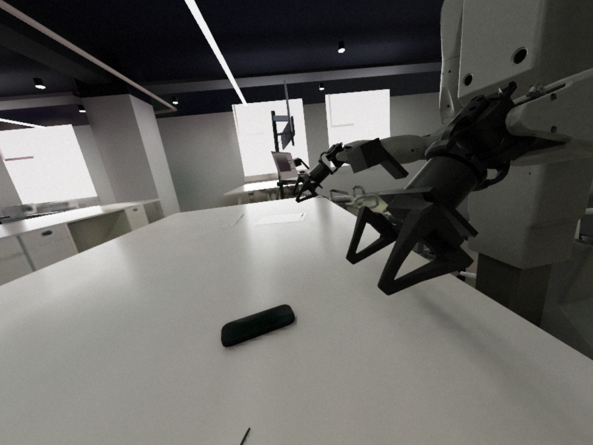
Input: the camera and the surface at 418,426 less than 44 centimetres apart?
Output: yes
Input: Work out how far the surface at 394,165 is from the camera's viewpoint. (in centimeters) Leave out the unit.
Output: 22.1
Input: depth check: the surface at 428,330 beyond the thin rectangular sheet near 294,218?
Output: no
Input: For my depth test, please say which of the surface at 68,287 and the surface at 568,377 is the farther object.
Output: surface at 68,287
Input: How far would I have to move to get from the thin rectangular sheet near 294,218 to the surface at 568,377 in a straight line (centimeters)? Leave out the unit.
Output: 89.8
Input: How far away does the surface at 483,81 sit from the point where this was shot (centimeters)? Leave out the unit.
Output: 49.1
